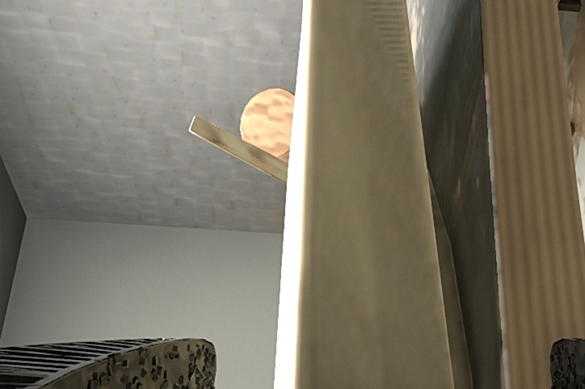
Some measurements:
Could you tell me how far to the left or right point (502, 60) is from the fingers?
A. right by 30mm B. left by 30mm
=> A
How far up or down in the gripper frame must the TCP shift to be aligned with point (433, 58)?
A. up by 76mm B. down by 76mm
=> A
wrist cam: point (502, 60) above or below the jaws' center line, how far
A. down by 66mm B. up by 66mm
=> B
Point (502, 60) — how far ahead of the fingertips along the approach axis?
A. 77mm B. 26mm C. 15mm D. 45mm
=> A
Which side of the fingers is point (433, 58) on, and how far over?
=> right by 15mm
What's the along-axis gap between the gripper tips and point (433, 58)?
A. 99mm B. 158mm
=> B
